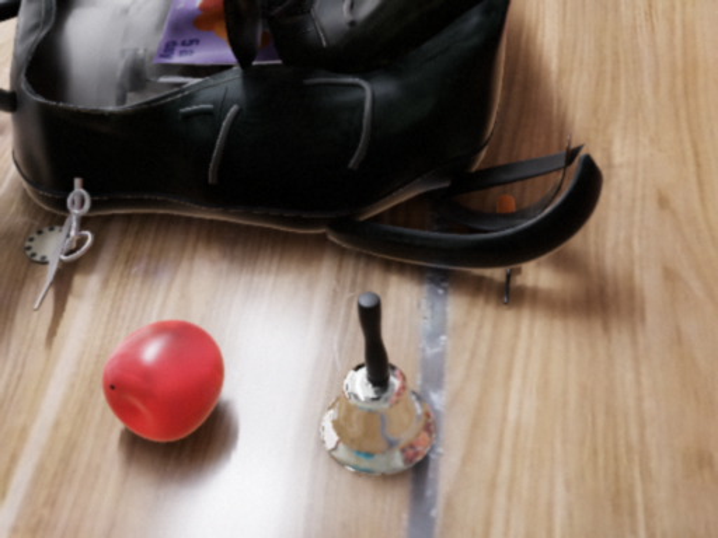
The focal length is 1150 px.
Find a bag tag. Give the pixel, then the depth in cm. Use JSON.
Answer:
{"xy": [41, 243], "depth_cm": 90.2}

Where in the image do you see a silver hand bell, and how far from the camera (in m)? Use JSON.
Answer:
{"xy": [372, 399], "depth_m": 0.716}

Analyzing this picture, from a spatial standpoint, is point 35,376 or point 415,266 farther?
point 415,266

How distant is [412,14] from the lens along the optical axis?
2.727 ft

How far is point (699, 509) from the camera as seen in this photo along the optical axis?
704mm

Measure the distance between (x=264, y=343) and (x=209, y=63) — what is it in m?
0.252

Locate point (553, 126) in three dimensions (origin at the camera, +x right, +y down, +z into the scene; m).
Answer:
(0.165, -0.121, 0.973)

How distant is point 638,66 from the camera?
3.366 feet

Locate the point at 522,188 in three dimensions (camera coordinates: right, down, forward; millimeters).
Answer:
(131, -65, 920)

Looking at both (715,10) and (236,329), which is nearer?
(236,329)

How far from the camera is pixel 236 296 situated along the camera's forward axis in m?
0.854

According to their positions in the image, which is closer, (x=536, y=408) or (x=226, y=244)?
(x=536, y=408)

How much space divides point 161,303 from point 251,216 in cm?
9.4

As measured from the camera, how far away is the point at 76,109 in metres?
0.831

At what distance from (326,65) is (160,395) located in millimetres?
288

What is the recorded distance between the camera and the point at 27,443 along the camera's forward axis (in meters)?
0.769

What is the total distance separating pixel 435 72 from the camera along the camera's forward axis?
826 millimetres

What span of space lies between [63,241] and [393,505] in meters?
0.333

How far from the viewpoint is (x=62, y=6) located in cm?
104.4
